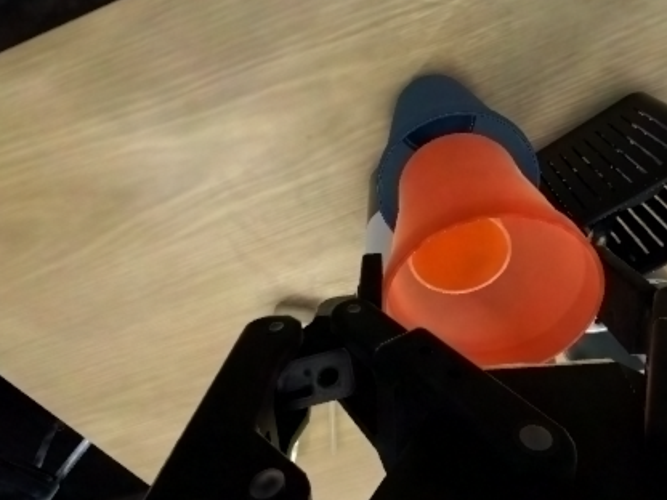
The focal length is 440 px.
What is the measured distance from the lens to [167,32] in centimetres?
30.1

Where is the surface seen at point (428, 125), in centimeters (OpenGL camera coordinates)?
(7.2, 9.3, -30.7)

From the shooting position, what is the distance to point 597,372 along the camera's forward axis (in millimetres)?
87

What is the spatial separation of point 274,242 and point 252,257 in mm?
26

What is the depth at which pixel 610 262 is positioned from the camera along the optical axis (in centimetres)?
13.0

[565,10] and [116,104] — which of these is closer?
[565,10]

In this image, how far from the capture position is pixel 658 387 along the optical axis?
0.071m

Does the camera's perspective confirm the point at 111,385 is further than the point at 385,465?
Yes

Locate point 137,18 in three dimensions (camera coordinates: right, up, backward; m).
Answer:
(-0.123, 0.153, -0.298)

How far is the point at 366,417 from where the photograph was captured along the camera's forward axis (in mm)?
112

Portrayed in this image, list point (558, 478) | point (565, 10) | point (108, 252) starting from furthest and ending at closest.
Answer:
point (108, 252) → point (565, 10) → point (558, 478)

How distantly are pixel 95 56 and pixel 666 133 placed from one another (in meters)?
0.375

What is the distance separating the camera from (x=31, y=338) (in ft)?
1.617

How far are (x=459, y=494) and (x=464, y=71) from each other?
287mm

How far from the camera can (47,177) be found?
0.380 meters

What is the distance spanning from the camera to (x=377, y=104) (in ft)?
1.027

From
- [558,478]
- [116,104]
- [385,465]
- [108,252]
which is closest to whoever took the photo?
[558,478]

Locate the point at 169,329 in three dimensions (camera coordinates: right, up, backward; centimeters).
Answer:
(-14.9, -7.1, -47.3)

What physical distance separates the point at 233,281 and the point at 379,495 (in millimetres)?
371

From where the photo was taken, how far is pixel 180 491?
74 millimetres

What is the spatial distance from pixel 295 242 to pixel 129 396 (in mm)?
278

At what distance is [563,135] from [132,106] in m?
0.320

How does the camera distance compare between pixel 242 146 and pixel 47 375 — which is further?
pixel 47 375
